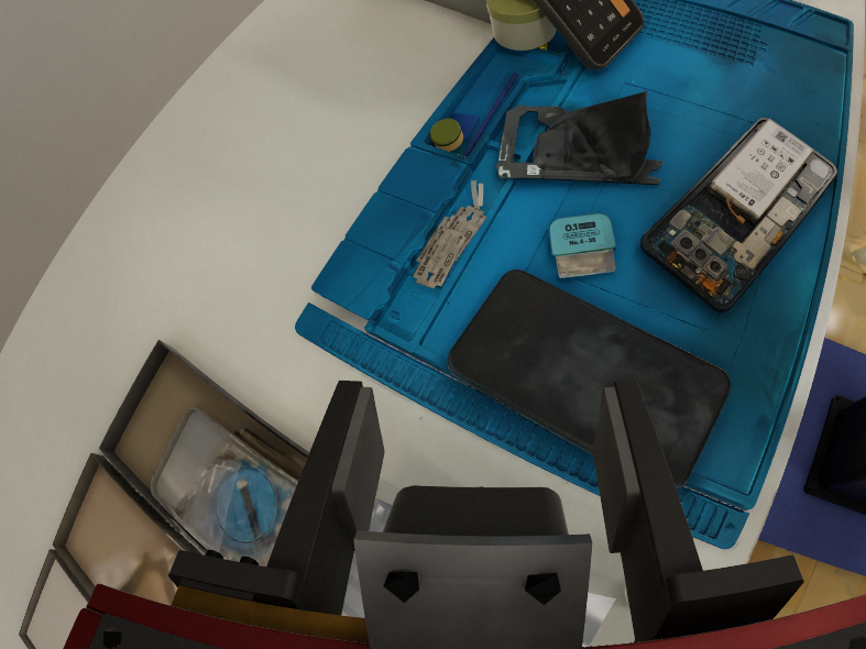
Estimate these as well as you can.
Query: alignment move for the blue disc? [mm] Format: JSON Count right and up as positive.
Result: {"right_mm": -151, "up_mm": -145}
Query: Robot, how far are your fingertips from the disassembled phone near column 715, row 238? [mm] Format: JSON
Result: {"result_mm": 227}
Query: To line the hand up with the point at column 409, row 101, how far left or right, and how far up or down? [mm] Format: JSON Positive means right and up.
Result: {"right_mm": -69, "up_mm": 23}
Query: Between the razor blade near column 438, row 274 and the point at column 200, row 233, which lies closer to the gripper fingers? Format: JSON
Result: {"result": "razor blade near column 438, row 274"}
